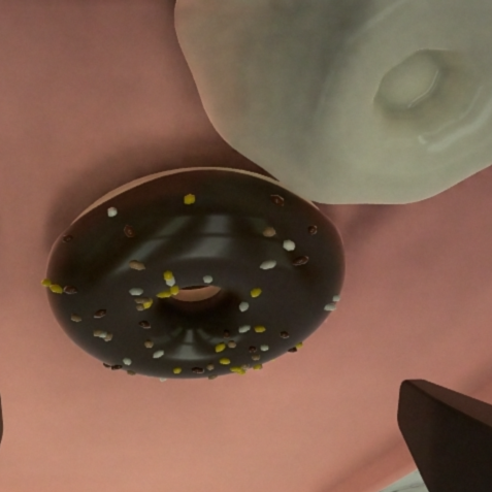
jaw alignment to the chocolate donut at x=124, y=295 (cm; positive means right and down) = -1.6, -2.3
fingertips to the chocolate donut along approach axis (cm) = 0.6
the spot at x=100, y=401 lateral side relative to the gripper = left
finger alignment to the spot at x=480, y=234 (cm; positive means right and down) = 6.9, -3.1
the spot at x=480, y=234 distance from lens (cm) = 12.8
forward reach from the gripper tips to the spot at x=100, y=401 (cm) = 7.4
